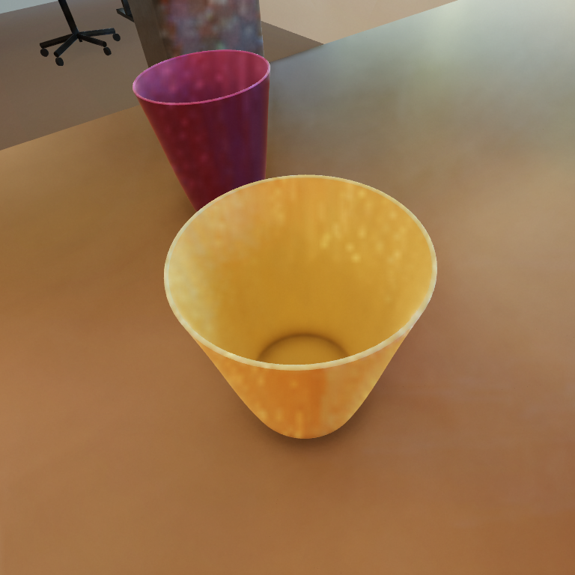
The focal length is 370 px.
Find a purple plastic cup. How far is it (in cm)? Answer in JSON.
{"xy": [221, 157], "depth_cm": 20.8}
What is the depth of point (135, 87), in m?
0.202
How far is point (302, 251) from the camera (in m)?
0.152
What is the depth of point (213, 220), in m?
0.128
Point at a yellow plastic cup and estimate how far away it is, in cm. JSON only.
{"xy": [323, 302], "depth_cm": 16.8}
